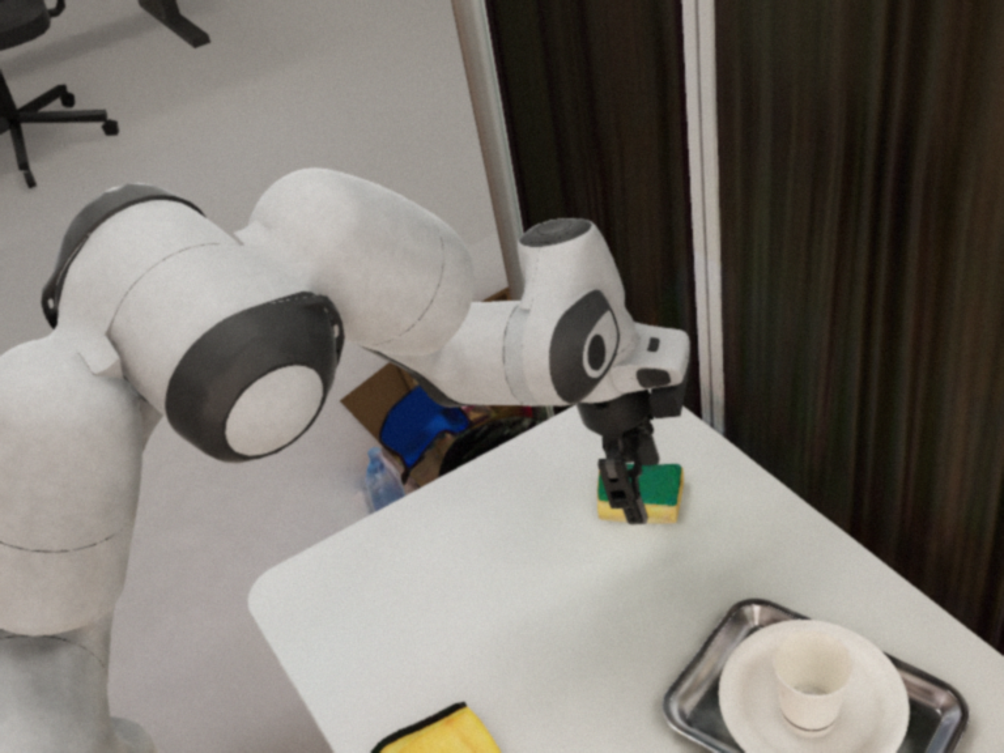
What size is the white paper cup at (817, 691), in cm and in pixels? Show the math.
Actual span: about 10.5 cm
Edge pixels: (807, 629), (825, 734)
Apparent span = sqrt((825 - 807)^2 + (734 - 629)^2) = 107 px
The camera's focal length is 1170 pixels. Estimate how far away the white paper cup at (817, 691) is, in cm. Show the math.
Depth = focal length * actual span / apparent span = 1170 * 10.5 / 107 = 114.8 cm
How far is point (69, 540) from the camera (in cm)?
72.1
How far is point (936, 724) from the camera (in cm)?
112.7
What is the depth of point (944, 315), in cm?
119.6
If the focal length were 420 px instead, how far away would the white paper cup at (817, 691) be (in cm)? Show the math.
Depth = focal length * actual span / apparent span = 420 * 10.5 / 107 = 41.2 cm
